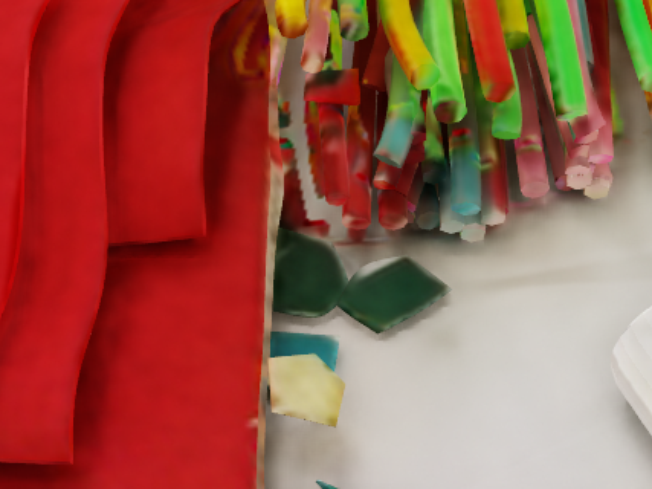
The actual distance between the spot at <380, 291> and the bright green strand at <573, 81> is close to 6cm.
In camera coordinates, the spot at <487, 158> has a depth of 36cm.
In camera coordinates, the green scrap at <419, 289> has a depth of 35cm.
